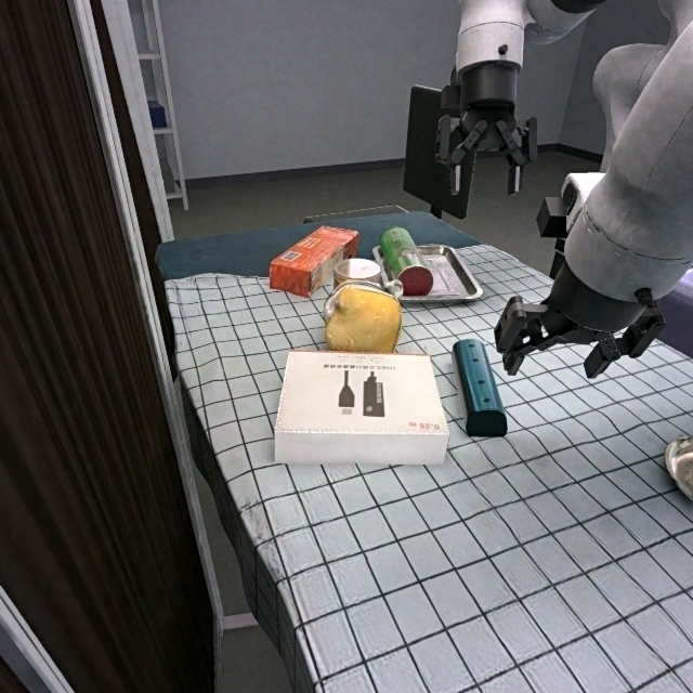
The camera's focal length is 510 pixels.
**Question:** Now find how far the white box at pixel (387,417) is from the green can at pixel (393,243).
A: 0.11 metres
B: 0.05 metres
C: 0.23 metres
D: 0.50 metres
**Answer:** D: 0.50 metres

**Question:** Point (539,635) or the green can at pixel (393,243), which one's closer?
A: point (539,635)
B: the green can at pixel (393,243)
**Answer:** A: point (539,635)

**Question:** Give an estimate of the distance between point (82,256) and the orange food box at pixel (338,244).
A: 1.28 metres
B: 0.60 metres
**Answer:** B: 0.60 metres

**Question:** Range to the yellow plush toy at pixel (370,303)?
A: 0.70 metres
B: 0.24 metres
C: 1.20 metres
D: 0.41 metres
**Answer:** A: 0.70 metres

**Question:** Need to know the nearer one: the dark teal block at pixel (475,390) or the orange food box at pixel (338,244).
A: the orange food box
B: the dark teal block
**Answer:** B: the dark teal block

